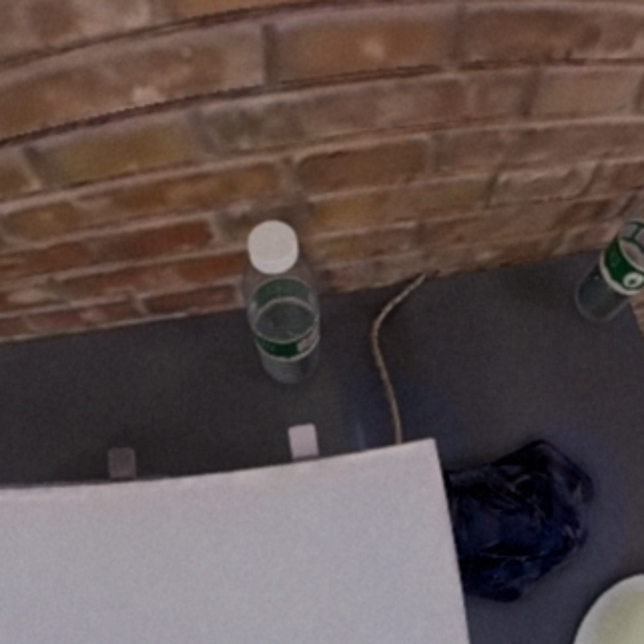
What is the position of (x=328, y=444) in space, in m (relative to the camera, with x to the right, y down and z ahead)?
(0.008, 0.125, 0.541)

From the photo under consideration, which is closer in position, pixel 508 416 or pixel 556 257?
pixel 508 416

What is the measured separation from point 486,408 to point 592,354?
0.15m

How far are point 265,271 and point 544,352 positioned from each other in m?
0.37

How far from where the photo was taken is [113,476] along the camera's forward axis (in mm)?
277

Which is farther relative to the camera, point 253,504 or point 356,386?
point 356,386

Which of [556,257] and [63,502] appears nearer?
[63,502]

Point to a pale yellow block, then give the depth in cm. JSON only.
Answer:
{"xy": [634, 616], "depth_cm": 40.2}

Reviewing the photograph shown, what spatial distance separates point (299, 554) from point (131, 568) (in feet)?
0.29

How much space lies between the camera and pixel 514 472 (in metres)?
0.51

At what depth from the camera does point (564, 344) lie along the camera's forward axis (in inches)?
22.90

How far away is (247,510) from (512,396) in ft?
1.26

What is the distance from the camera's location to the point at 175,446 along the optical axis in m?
0.54

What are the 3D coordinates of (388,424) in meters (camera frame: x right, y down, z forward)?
(0.070, 0.106, 0.549)

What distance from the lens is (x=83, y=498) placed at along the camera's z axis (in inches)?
10.43

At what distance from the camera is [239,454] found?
536mm

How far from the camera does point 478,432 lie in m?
0.54

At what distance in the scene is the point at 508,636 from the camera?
1.503 feet
